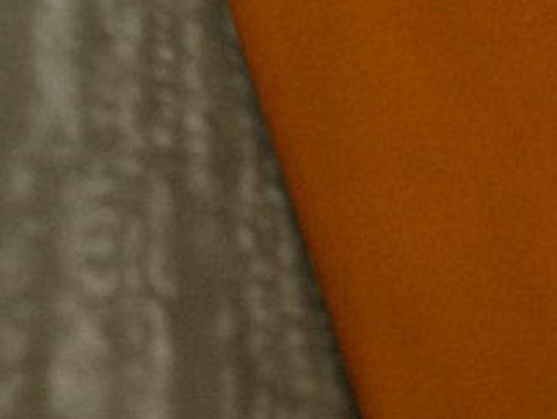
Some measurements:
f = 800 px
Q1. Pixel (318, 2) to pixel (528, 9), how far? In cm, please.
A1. 6.0 cm

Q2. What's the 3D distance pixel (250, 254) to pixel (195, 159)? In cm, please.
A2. 2.6 cm

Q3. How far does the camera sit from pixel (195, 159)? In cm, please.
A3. 19.1 cm

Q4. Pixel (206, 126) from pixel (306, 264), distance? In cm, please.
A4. 4.1 cm

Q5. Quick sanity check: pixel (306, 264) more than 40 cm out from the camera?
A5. No

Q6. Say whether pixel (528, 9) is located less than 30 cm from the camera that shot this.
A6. Yes

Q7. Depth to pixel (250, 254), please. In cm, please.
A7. 18.7 cm

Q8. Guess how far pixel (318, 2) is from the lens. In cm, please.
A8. 18.5 cm

